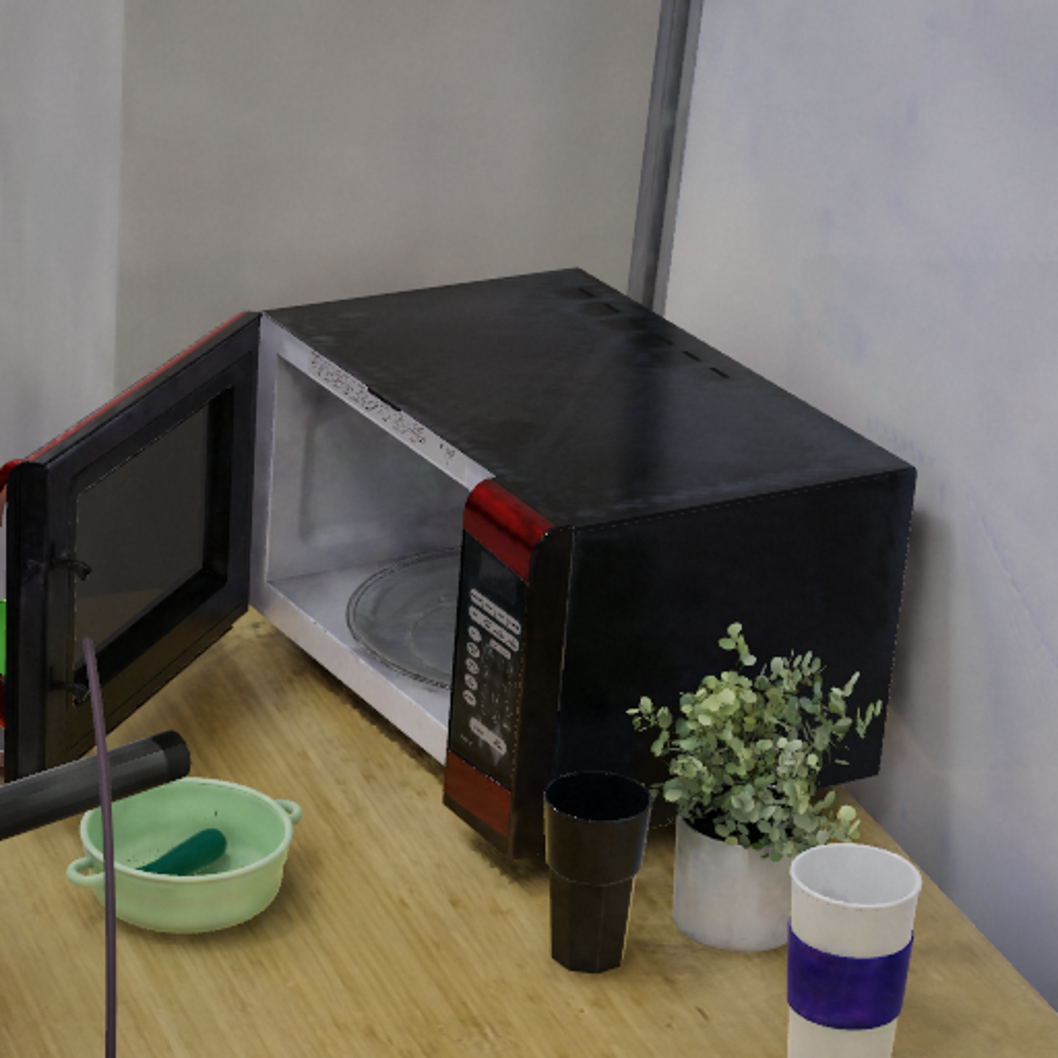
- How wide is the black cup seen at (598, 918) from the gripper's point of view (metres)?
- 0.06 m.
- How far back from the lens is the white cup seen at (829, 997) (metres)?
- 2.50 m.
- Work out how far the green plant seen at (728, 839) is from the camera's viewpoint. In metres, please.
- 2.67 m.
